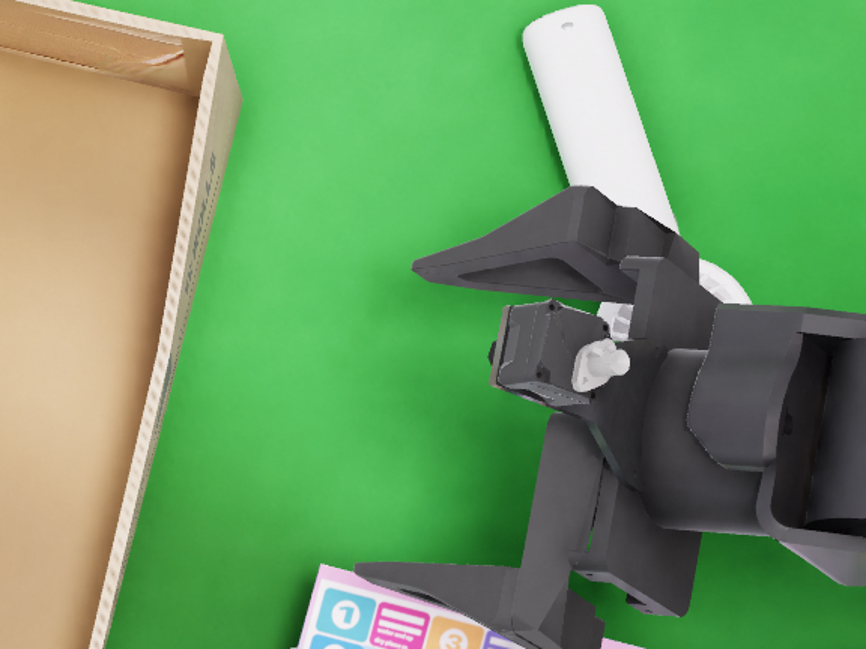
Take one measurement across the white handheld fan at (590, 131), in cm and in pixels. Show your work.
Actual span ≈ 3.0 cm
Opposite edges: (556, 143), (638, 115)
Span in pixels = sqrt((638 - 556)^2 + (143 - 115)^2) = 87 px
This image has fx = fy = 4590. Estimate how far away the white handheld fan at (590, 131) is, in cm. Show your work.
Depth = focal length * actual span / span in pixels = 4590 * 3.0 / 87 = 158.3 cm
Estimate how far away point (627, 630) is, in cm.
159.1
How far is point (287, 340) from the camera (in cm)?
161.7
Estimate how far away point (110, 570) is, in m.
1.532
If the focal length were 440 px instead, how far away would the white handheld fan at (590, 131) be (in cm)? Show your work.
Depth = focal length * actual span / span in pixels = 440 * 3.0 / 87 = 15.2 cm
